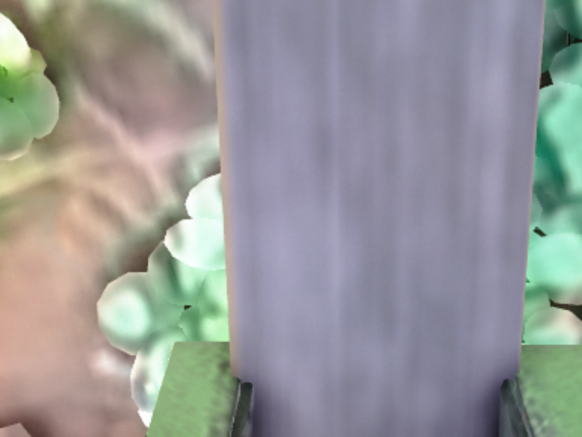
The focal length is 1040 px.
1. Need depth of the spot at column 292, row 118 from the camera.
About 85 mm.
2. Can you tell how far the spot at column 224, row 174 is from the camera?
About 87 mm.
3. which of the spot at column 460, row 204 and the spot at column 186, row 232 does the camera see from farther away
The spot at column 186, row 232.
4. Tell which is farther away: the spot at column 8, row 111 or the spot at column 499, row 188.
The spot at column 8, row 111.
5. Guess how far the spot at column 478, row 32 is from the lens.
About 82 mm.
